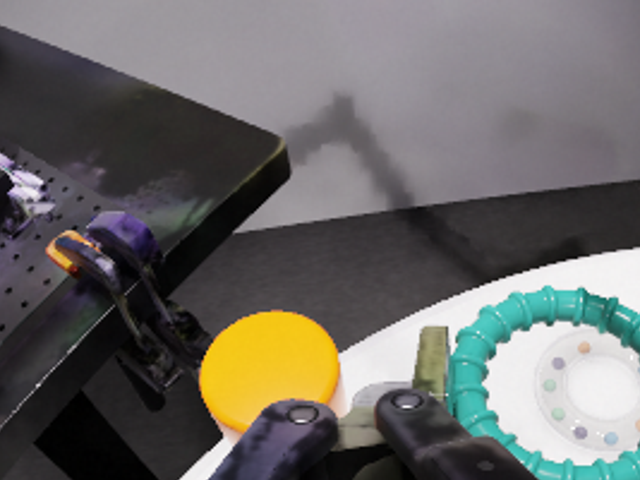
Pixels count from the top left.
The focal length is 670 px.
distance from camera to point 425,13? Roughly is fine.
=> 1.5 m
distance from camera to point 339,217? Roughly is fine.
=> 2.0 m
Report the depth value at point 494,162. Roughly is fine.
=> 1.9 m
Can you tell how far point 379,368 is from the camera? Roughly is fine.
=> 0.4 m
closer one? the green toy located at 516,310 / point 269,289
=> The green toy located at 516,310
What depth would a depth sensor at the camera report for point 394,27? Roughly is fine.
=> 1.6 m
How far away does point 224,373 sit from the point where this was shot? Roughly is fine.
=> 0.2 m
